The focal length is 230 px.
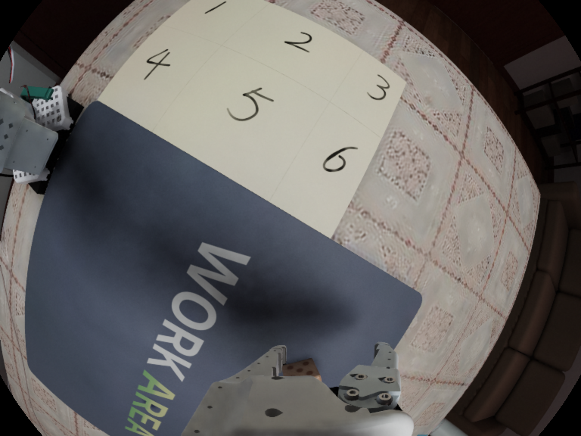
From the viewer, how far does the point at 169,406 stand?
156 mm

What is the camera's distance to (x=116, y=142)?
149 mm

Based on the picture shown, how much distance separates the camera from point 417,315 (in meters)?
0.202

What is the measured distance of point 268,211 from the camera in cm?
17.2

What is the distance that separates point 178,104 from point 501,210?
0.414m

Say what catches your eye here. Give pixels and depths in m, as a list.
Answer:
- numbered paper sheet [231, 85]: 0.166 m

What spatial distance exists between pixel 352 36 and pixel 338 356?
0.329m

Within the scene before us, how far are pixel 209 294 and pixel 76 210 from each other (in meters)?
0.150

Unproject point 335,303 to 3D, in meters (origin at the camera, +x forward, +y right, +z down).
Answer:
(0.182, 0.038, 0.073)

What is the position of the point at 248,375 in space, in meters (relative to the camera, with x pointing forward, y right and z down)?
(0.084, -0.019, 0.070)

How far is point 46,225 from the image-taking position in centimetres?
13.4

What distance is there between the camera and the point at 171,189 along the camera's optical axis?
0.159 metres

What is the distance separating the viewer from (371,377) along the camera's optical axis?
0.193 feet

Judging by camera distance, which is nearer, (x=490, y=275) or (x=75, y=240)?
(x=75, y=240)

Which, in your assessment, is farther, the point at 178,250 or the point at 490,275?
the point at 490,275

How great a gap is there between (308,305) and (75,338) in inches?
9.94

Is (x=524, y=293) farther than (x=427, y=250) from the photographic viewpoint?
Yes

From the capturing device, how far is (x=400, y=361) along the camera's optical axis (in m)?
0.201
